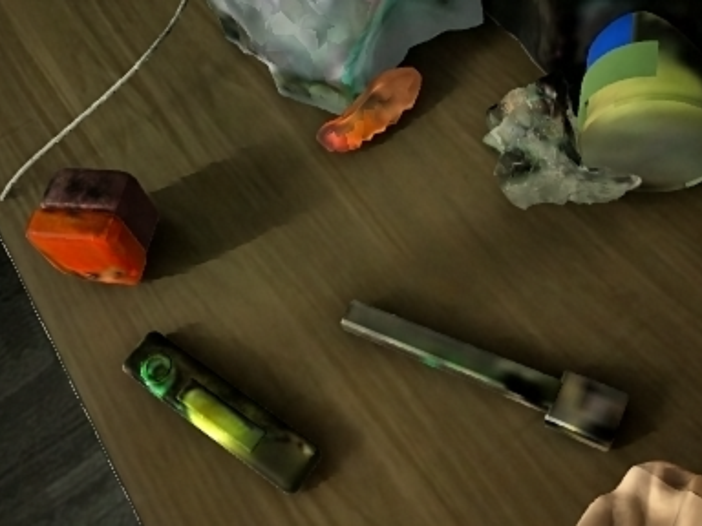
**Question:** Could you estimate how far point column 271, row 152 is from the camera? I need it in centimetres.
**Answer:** 44.8cm.

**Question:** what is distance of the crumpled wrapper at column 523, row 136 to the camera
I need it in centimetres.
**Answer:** 39.9cm.

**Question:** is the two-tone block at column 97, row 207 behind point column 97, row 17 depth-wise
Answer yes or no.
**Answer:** No.

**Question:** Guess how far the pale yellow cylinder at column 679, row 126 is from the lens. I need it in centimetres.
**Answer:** 35.1cm.

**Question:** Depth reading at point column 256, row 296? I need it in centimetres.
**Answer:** 40.6cm.

